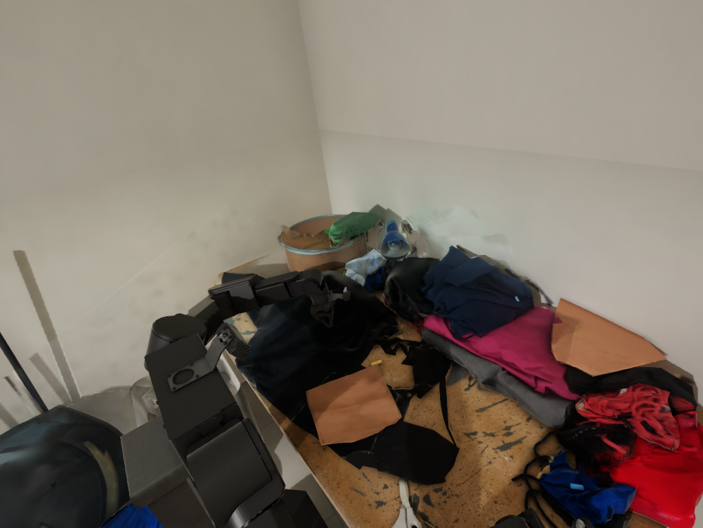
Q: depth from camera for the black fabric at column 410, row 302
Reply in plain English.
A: About 1315 millimeters from the camera.
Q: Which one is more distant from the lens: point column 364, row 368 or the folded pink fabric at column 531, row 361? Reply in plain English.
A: Farther: point column 364, row 368
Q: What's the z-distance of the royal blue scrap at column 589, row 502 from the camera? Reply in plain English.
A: Around 739 millimeters.
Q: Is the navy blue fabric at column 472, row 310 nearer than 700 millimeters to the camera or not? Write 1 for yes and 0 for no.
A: 0
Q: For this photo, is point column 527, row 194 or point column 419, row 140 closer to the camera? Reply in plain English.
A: It looks like point column 527, row 194 is nearer.
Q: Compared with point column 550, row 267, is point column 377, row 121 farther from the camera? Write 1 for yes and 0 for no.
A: 1
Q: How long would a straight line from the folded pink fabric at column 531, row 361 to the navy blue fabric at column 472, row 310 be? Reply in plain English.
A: Approximately 220 millimeters.
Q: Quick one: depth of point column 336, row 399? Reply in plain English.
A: It's about 1106 millimeters away.
